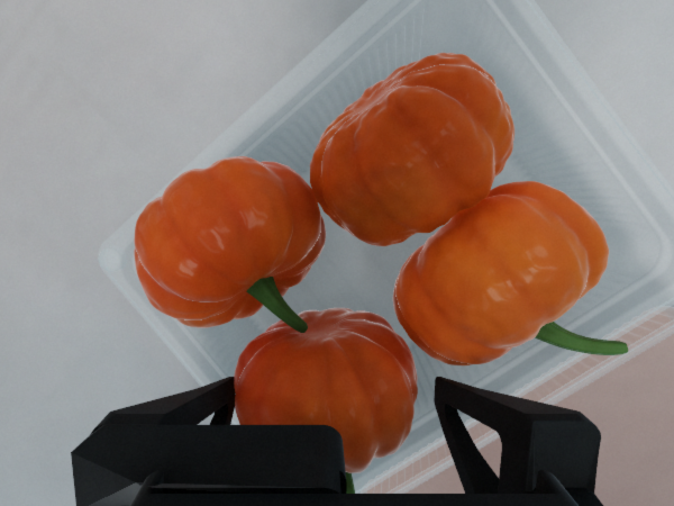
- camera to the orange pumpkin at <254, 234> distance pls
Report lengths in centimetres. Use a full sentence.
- The orange pumpkin at <254, 234> has a depth from the camera of 13.7 centimetres.
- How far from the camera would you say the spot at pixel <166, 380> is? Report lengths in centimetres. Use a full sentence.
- The scene depth at the spot at pixel <166, 380> is 24.0 centimetres.
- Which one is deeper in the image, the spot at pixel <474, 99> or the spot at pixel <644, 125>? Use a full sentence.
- From the camera's viewpoint, the farther of the spot at pixel <644, 125> and the spot at pixel <474, 99> is the spot at pixel <644, 125>.
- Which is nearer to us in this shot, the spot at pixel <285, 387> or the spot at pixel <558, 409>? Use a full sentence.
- In this photo, of the spot at pixel <285, 387> and the spot at pixel <558, 409>, the one closer to the camera is the spot at pixel <558, 409>.
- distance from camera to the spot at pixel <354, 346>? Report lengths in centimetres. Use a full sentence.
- In camera coordinates, the spot at pixel <354, 346> has a depth of 15.5 centimetres.
